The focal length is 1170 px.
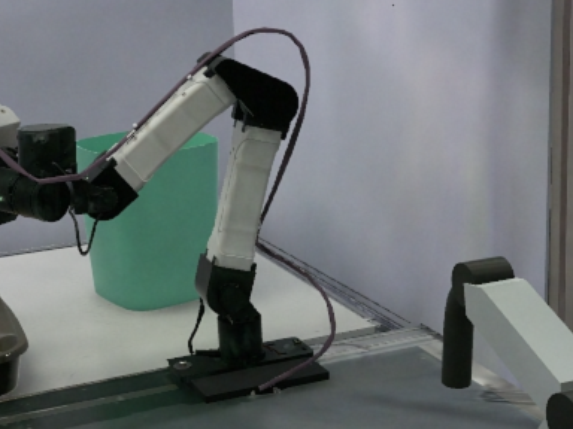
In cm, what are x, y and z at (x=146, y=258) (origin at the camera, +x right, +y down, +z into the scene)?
(-22.2, 7.0, 187.1)

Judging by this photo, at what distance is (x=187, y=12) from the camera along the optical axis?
7.604ft

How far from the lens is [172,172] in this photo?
1.854 m

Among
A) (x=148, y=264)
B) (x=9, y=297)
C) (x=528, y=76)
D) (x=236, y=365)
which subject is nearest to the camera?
(x=528, y=76)

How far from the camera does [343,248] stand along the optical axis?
2020 mm

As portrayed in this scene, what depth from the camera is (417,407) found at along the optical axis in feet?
4.885

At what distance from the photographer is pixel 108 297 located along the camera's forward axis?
6.385ft

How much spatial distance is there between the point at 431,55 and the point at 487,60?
0.141 m

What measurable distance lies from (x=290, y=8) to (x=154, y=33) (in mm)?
334

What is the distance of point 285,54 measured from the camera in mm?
2143

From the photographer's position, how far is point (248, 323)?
1.597 m

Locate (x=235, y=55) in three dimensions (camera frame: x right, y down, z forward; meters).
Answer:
(-0.104, -0.321, 2.375)

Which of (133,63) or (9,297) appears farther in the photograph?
(133,63)

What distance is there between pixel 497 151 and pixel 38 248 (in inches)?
42.30

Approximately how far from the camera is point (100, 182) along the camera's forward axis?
1.484 metres

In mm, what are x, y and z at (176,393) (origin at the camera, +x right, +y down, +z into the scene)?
(-145, 238, 1557)

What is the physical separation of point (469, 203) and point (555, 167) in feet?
0.638

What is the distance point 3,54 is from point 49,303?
52.3 cm

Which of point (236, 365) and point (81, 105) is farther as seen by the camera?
point (81, 105)

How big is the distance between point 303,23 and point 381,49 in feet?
0.932

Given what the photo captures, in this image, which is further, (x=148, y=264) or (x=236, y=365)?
(x=148, y=264)

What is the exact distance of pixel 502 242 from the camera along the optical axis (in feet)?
5.144

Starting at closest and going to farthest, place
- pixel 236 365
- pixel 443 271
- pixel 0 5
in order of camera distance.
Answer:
pixel 236 365 → pixel 443 271 → pixel 0 5
